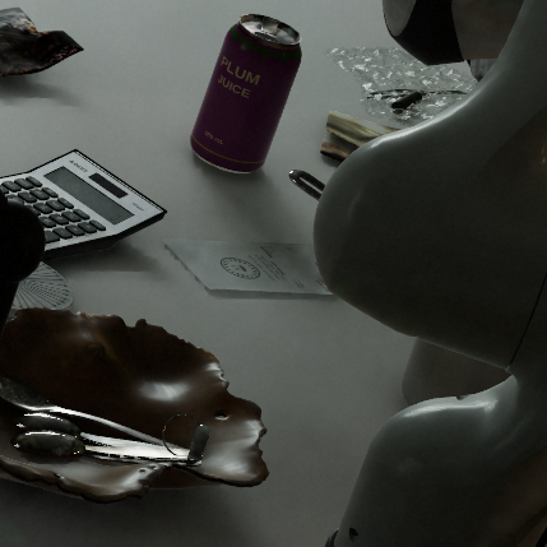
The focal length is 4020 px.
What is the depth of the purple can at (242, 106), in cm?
334.2
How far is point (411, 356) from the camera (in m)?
3.030
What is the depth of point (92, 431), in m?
2.804
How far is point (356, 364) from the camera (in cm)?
307.4
